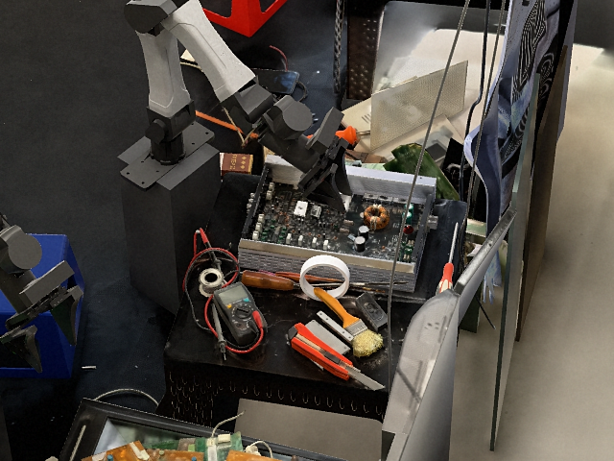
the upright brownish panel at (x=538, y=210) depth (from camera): 3.99 m
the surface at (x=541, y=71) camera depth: 3.82 m
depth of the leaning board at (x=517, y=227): 3.64 m
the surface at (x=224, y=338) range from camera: 3.67 m
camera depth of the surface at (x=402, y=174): 3.88 m
